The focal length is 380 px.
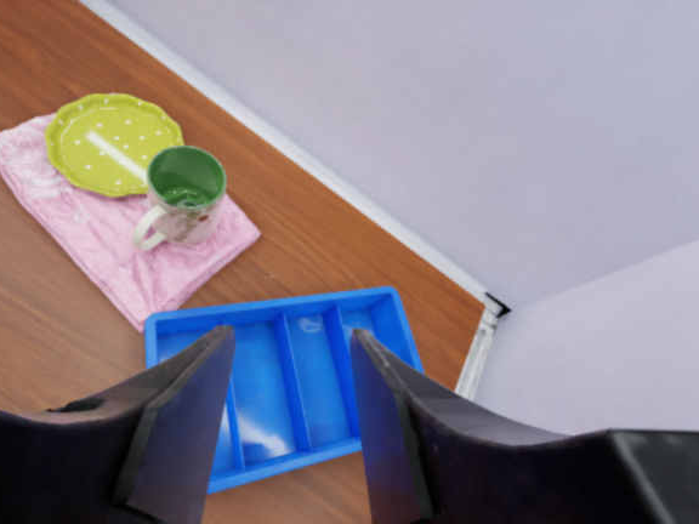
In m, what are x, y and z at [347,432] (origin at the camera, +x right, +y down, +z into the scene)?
(-0.005, 0.241, 0.547)

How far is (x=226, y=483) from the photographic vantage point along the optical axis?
387 mm

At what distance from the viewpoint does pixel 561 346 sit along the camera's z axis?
0.63 meters

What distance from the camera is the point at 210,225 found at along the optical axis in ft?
1.75

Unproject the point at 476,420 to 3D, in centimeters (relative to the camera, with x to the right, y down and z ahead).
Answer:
(2.2, 2.8, 7.1)

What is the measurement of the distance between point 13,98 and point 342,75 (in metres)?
0.52

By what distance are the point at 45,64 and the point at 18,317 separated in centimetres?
44.1

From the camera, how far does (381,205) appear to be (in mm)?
765

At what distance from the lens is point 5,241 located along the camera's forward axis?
45.9 centimetres

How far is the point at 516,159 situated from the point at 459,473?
59.5 cm

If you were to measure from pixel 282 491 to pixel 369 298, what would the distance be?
0.28 m

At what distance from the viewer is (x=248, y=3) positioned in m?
0.59

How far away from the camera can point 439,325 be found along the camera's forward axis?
699 millimetres

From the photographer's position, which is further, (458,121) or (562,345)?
(562,345)

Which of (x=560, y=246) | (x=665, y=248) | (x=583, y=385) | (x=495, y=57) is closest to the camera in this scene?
(x=495, y=57)

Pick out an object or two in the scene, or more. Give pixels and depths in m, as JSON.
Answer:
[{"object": "mug", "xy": [189, 225], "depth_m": 0.500}, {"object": "yellow green plate", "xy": [113, 138], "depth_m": 0.568}]

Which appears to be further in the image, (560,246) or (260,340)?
(560,246)

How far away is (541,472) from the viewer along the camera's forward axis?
1.66 inches
